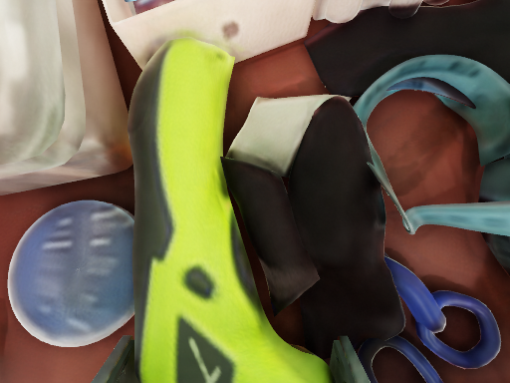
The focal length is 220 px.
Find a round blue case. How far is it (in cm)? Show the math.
Position in the image: (63, 282)
Edges: (71, 202), (71, 346)
Size in the image = 346 - 202 = 144 px
Real size ≈ 7.1 cm
Distance from the camera = focal length × real size / size in the image = 220 × 7.1 / 144 = 10.8 cm
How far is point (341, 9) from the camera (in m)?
0.131
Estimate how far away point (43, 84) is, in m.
0.068
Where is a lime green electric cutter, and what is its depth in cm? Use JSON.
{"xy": [223, 326], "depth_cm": 8.1}
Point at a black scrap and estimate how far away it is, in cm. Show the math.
Position in the image: (328, 214)
Edges: (250, 240), (383, 199)
Size in the image = √((383 - 250)² + (240 - 199)²) = 139 px
Real size ≈ 6.1 cm
Distance from the camera = focal length × real size / size in the image = 220 × 6.1 / 139 = 9.7 cm
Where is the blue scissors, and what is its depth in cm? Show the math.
Position in the image: (485, 348)
Edges: (422, 341), (447, 290)
Size in the image = √((447 - 422)² + (341 - 290)²) = 57 px
Real size ≈ 2.8 cm
Distance from the camera = focal length × real size / size in the image = 220 × 2.8 / 57 = 10.8 cm
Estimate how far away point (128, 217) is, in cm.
11.8
